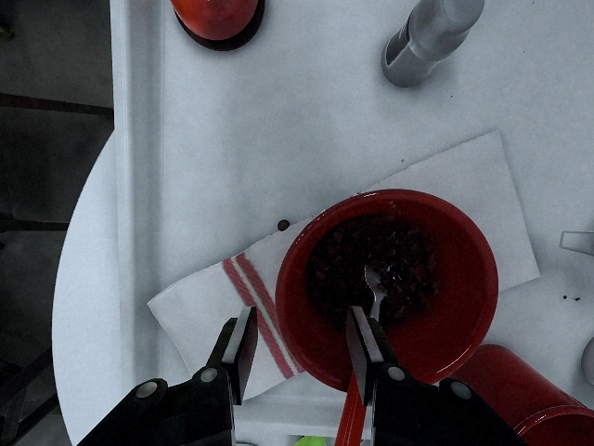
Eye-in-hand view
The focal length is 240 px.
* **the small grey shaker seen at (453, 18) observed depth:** 13.2 cm
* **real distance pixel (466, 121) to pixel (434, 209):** 10.3 cm
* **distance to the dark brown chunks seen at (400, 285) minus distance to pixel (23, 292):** -83.8 cm
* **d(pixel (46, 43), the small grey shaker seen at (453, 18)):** 129.9 cm
